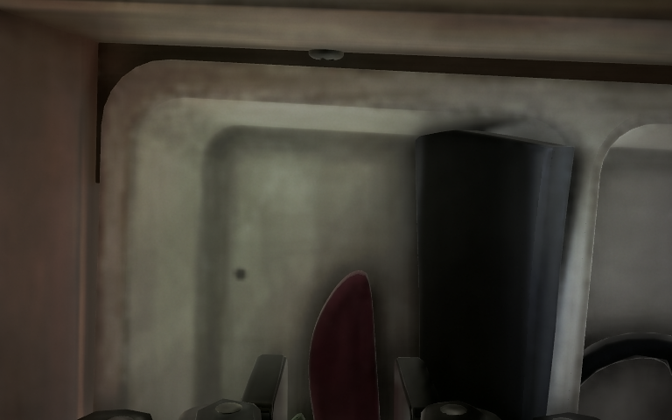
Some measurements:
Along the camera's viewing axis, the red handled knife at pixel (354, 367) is 18.0 centimeters out.
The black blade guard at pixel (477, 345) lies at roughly 16.0 centimeters from the camera.
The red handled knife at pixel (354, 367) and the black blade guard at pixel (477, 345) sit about 3.4 centimeters from each other.
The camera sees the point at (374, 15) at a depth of 10.3 centimeters.
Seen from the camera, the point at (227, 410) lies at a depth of 12.7 centimeters.
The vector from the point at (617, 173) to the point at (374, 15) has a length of 10.3 centimeters.
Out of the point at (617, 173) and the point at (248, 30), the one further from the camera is the point at (617, 173).
